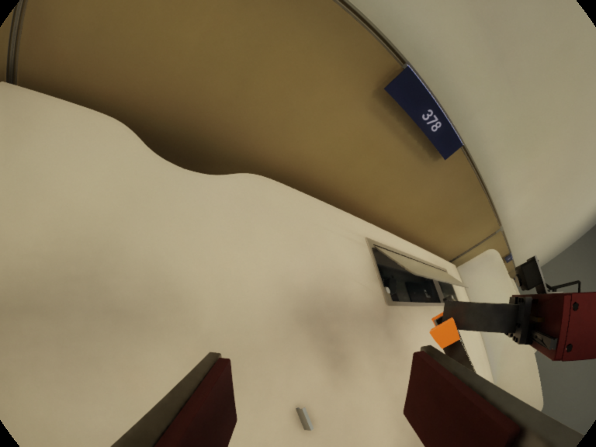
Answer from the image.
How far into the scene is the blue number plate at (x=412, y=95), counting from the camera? Approximately 0.300 meters.
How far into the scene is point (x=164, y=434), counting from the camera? Approximately 0.025 meters.
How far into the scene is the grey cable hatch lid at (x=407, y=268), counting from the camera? Approximately 0.405 meters.
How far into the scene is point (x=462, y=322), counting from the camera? Approximately 0.168 meters.
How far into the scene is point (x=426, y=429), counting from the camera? Approximately 0.041 meters.
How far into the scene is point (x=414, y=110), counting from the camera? Approximately 0.321 meters.
